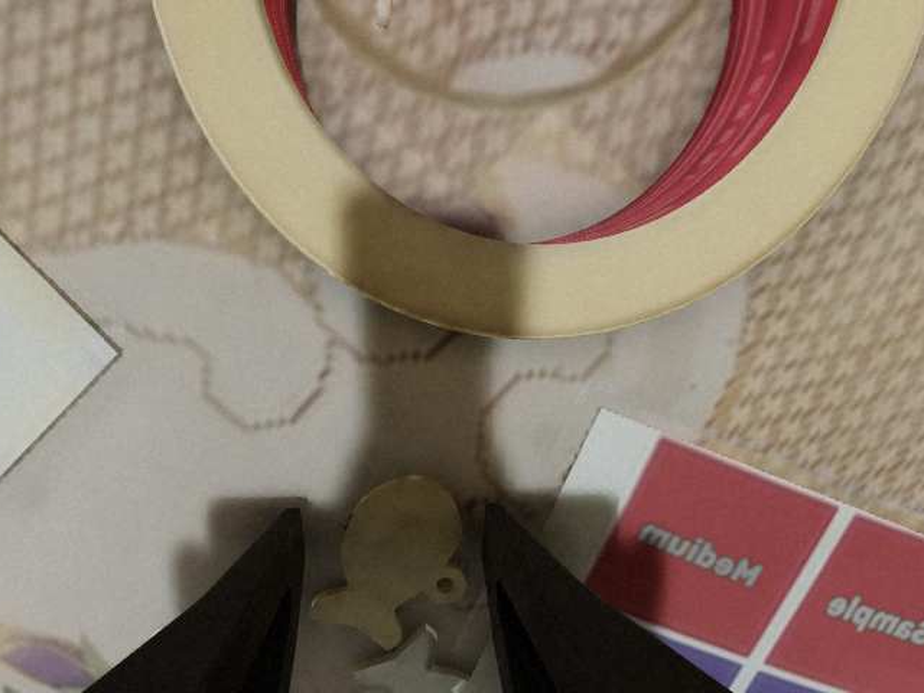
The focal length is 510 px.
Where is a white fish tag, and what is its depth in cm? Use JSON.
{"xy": [387, 670], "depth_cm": 11.5}
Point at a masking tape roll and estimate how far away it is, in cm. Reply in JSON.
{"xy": [230, 71], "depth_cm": 6.8}
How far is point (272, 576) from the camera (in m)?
0.080
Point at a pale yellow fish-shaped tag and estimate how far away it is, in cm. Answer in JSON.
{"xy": [420, 542], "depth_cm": 10.9}
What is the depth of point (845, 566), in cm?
11.5
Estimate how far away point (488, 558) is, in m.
0.103
